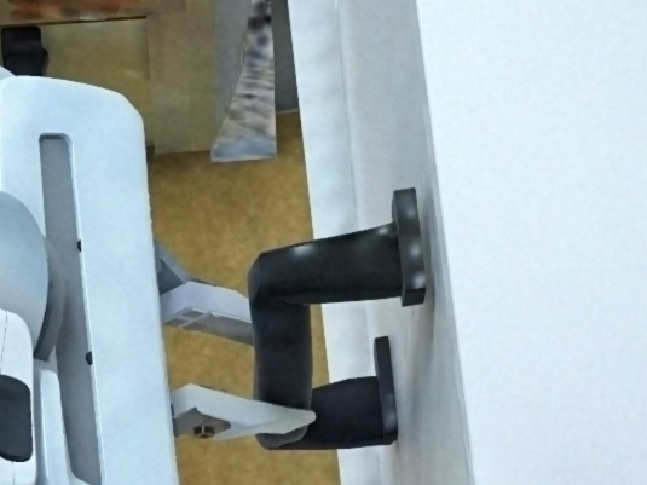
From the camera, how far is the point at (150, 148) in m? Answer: 1.461 m
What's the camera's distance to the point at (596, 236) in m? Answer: 0.755 m
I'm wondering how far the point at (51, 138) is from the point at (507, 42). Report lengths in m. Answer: 0.204 m
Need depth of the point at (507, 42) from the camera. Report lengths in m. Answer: 0.780 m
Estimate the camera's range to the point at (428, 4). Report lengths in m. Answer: 0.784 m
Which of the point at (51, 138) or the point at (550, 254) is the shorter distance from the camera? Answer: the point at (550, 254)
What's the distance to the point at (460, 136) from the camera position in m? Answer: 0.767 m
